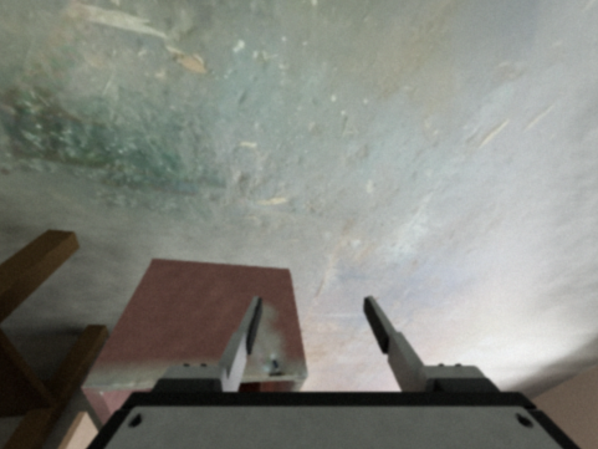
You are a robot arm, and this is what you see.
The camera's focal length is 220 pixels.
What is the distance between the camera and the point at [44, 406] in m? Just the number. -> 0.726
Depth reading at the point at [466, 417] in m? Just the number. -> 0.074
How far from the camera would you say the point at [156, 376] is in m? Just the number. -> 0.320
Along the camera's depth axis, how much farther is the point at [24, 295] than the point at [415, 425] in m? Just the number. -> 0.510
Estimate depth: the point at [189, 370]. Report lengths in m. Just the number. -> 0.096
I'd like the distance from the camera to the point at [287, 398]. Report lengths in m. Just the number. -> 0.081
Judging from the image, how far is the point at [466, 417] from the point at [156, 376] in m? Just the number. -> 0.400
